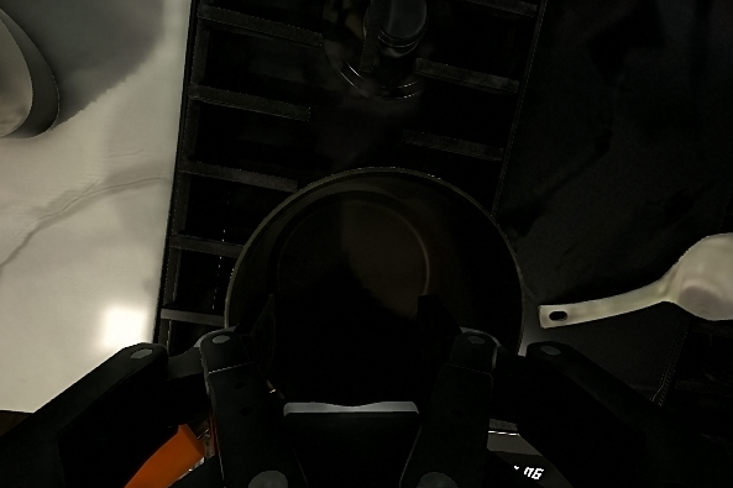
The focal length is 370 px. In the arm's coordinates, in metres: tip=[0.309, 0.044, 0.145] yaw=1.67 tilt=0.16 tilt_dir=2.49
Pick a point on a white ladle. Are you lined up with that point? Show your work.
White ladle: at (706, 294)
Where the gripper would land: (325, 253)
Error right in the image ≈ 0.365 m
Error up in the image ≈ -0.046 m
Image right, in the arm's axes = (cos(yaw), sin(yaw)) = (cos(1.67), sin(1.67)) = (-0.099, 0.995)
Image up, in the arm's axes = (-sin(yaw), cos(yaw)) = (-0.995, -0.099)
Move = error right · image right + error up · image up = 0.365 · (-0.099, 0.995) + (-0.046) · (-0.995, -0.099) = (0.010, 0.368) m
Target = tip + move = (0.309, 0.044) + (0.010, 0.368) = (0.319, 0.412) m
Distance to move = √(0.010² + 0.368²) = 0.368 m
Lined up (within 0.02 m)? 0.368 ≥ 0.02, so no
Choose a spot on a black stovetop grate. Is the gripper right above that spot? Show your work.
Black stovetop grate: at (199, 77)
Where the gripper would land: (325, 253)
Error right in the image ≈ -0.096 m
Error up in the image ≈ 0.141 m
Image right, in the arm's axes = (cos(yaw), sin(yaw)) = (cos(1.67), sin(1.67)) = (-0.099, 0.995)
Image up, in the arm's axes = (-sin(yaw), cos(yaw)) = (-0.995, -0.099)
Move = error right · image right + error up · image up = -0.096 · (-0.099, 0.995) + 0.141 · (-0.995, -0.099) = (-0.131, -0.109) m
Target = tip + move = (0.309, 0.044) + (-0.131, -0.109) = (0.178, -0.065) m
Distance to move = √((-0.131)² + (-0.109)²) = 0.170 m
Lined up (within 0.02 m)? 0.170 ≥ 0.02, so no
